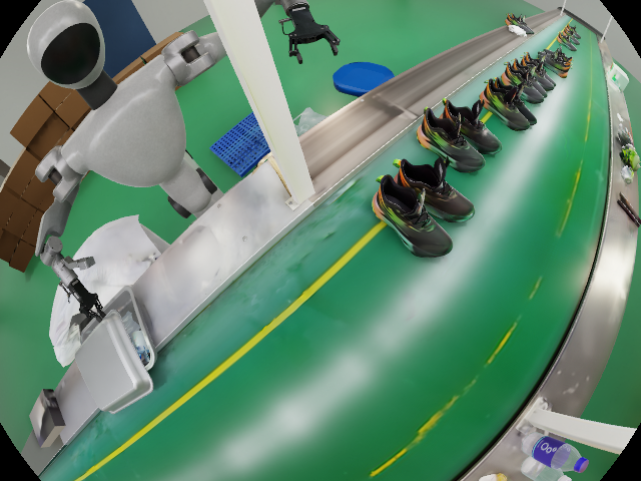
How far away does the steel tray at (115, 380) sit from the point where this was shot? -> roughly 0.47 m
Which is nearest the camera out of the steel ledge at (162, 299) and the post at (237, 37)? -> the post
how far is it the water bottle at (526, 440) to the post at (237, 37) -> roughly 1.01 m
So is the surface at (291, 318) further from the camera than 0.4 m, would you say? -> yep
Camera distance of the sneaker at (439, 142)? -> roughly 0.68 m
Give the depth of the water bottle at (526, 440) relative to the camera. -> roughly 0.34 m
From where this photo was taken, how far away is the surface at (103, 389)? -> roughly 0.48 m
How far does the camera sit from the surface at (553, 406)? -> roughly 0.37 m
